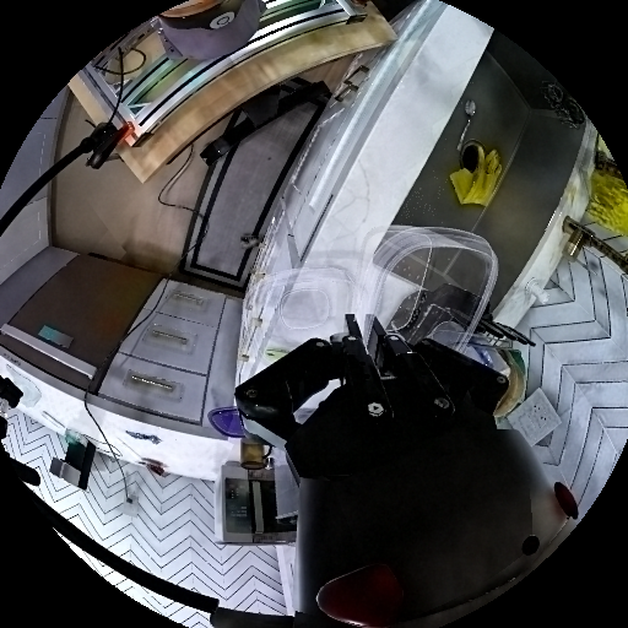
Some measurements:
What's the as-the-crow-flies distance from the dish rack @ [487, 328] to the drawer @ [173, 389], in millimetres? 858
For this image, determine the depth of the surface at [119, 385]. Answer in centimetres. 55.3
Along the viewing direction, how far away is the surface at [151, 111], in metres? 0.220
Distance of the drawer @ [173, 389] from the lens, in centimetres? 66.4
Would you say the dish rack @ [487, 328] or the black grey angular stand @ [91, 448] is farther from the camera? black grey angular stand
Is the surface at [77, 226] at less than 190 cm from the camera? Yes
